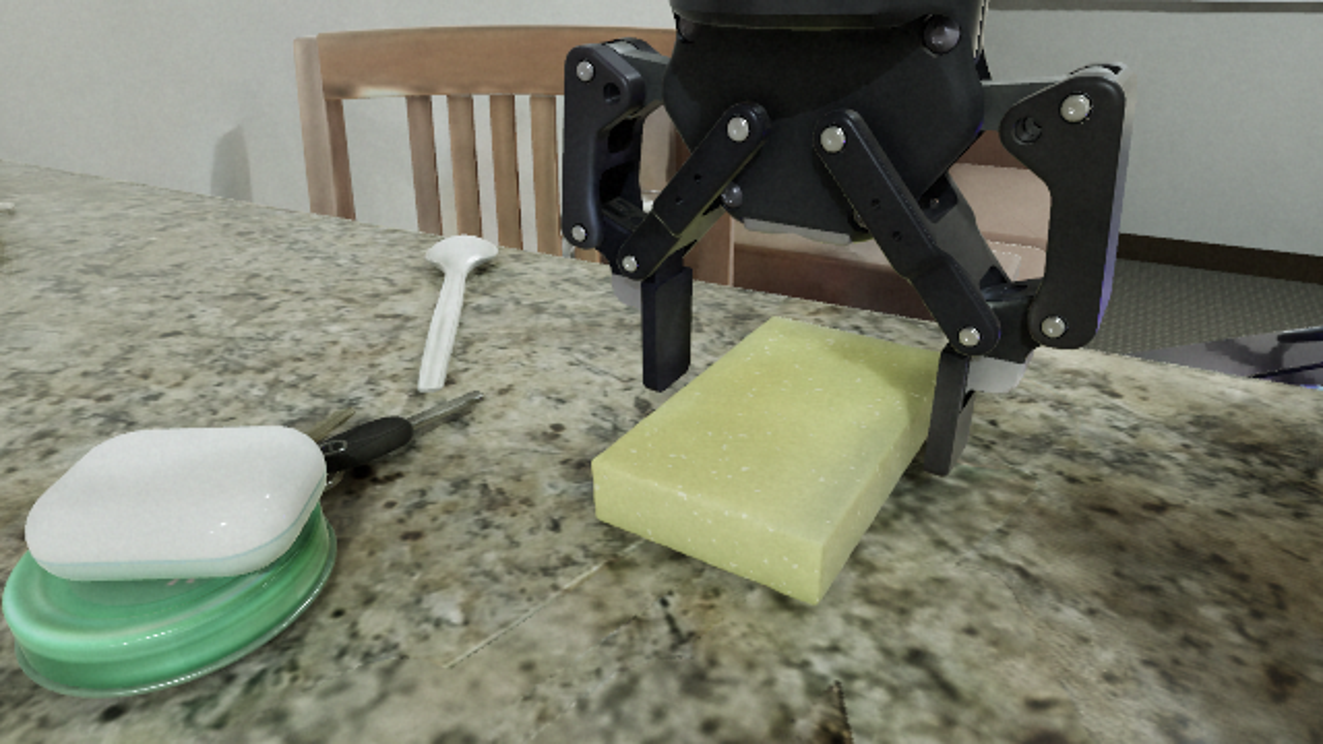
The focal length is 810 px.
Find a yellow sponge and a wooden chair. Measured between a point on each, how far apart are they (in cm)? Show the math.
Yellow sponge: at (786, 519), depth ≈ 19.7 cm
Wooden chair: at (451, 73), depth ≈ 86.1 cm
Difference across the image ≈ 43.3 cm
Depth difference = 86.1 − 19.7 = 66.4 cm
Distance = √(difference across the image² + depth difference²) = √(43.3² + 66.4²) = 79.3 cm
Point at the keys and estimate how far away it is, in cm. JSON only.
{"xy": [364, 441], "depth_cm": 25.5}
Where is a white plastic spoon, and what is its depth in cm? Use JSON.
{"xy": [472, 251], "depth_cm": 41.0}
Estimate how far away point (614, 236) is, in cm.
24.9
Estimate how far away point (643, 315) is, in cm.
25.2
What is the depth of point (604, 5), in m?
1.479
